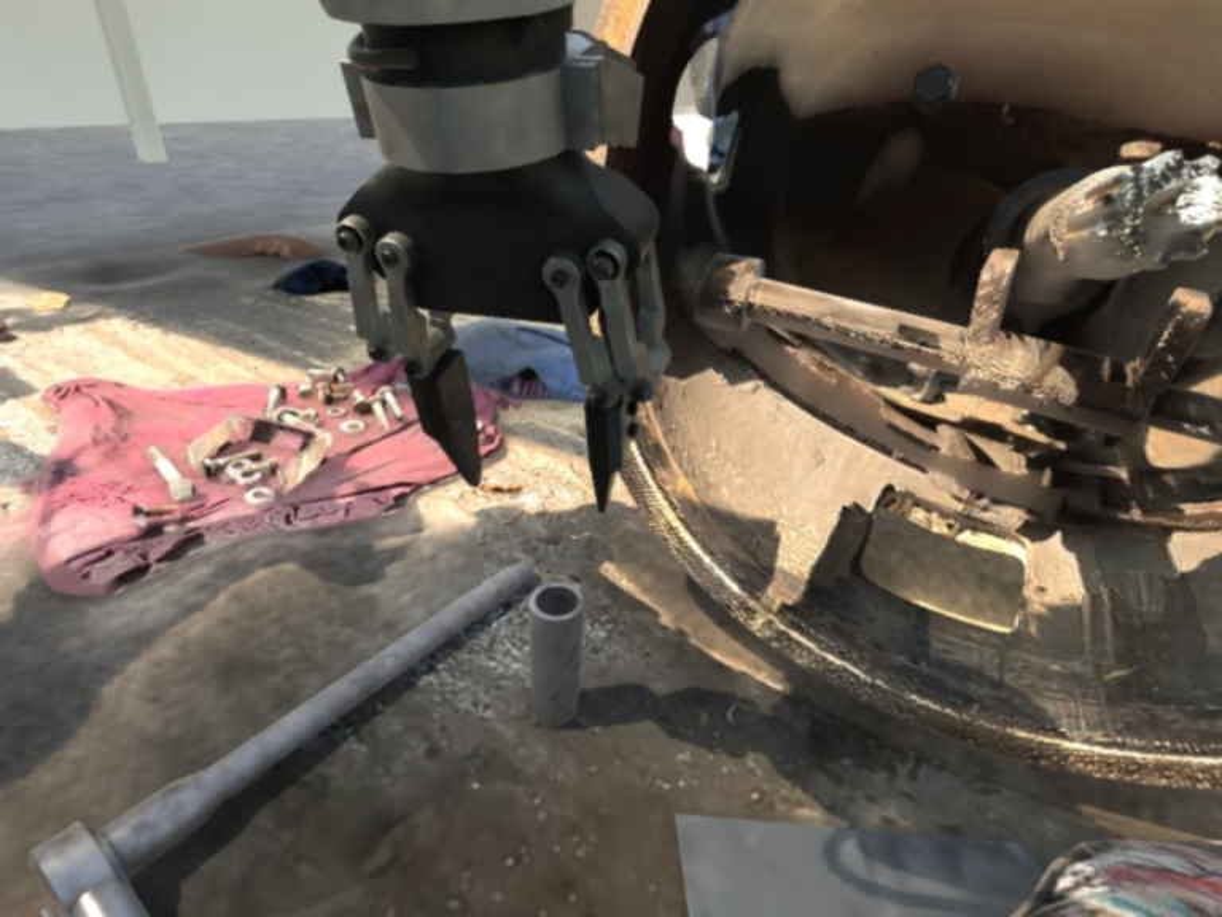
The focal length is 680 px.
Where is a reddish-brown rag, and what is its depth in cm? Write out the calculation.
Location: (236, 250)
Endpoints: (194, 245), (319, 245)
Apparent size = 319 − 194 = 125 px
Actual size ≈ 20.4 cm
Depth = focal length × actual size ÷ apparent size = 680 × 20.4 ÷ 125 = 111.0 cm
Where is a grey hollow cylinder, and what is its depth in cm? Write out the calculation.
Location: (564, 675)
Endpoints: (530, 654), (581, 654)
Apparent size = 581 − 530 = 51 px
Actual size ≈ 2.6 cm
Depth = focal length × actual size ÷ apparent size = 680 × 2.6 ÷ 51 = 34.7 cm
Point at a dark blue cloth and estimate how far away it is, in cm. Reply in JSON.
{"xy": [306, 279], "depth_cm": 94.5}
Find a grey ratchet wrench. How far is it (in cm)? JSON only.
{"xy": [70, 874], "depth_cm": 25.4}
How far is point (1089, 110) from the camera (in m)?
0.41
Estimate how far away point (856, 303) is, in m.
0.38
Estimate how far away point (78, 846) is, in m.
0.26
